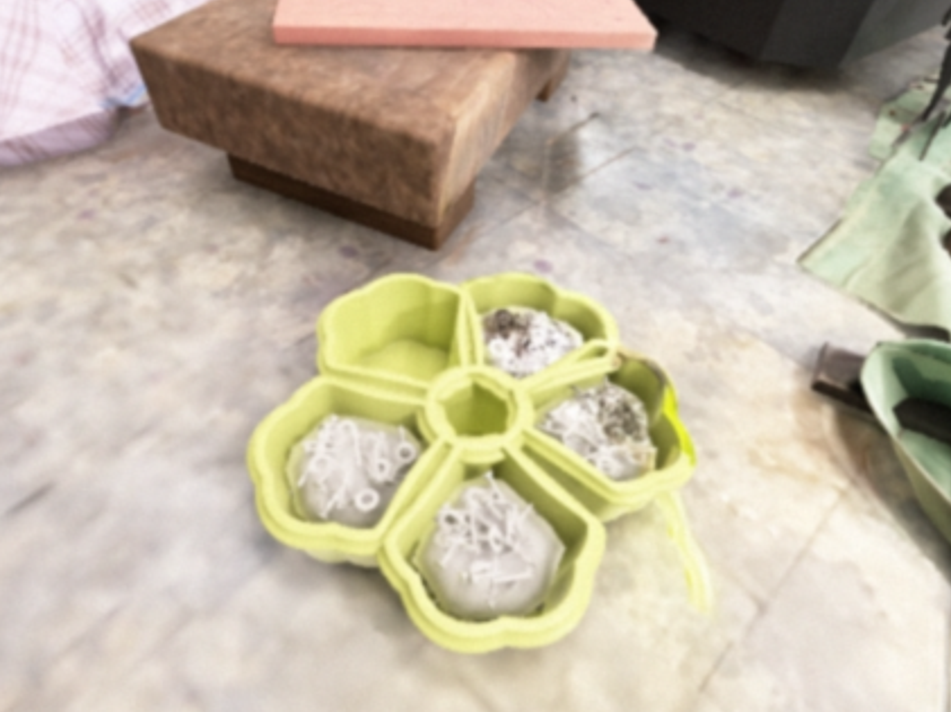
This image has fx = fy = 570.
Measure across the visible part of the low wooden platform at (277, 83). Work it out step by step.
True size ~ 26.3 cm
Edge pixels: (128, 40), (496, 148)
Apparent size = sqrt((496 - 128)**2 + (148 - 40)**2) = 384 px
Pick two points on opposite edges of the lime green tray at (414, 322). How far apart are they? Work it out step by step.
True size ~ 18.3 cm
Edge pixels: (318, 342), (605, 531)
Apparent size = sqrt((605 - 318)**2 + (531 - 342)**2) = 344 px
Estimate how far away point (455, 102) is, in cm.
36.7
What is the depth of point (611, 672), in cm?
27.8
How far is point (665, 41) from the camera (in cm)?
77.4
